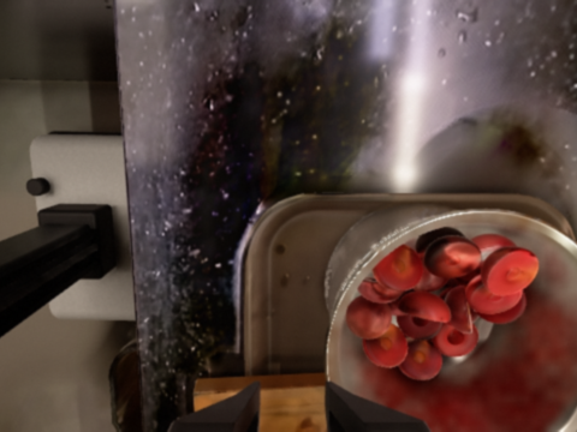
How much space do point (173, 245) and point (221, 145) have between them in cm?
9.8

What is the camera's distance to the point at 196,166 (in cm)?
31.4

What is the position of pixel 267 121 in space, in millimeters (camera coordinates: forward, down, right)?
(307, -77, -18)

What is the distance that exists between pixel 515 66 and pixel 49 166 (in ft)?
3.01

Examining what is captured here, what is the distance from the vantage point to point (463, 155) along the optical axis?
1.037ft

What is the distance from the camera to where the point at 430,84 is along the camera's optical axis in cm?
30.3

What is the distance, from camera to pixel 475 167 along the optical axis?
0.32m

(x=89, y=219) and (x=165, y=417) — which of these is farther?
(x=89, y=219)

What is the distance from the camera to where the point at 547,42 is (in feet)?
0.98

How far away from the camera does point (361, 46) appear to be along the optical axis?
0.971 ft

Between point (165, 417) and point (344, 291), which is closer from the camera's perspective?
point (344, 291)

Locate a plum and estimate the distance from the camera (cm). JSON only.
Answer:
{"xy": [369, 318], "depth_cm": 27.7}

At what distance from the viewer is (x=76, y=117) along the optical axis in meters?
1.02

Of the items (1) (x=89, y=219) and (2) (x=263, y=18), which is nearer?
(2) (x=263, y=18)

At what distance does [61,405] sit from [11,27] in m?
1.22

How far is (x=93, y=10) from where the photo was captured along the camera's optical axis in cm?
37.1

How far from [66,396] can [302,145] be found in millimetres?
1324

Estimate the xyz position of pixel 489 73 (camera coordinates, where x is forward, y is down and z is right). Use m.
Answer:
(0.302, -0.114, 0.161)
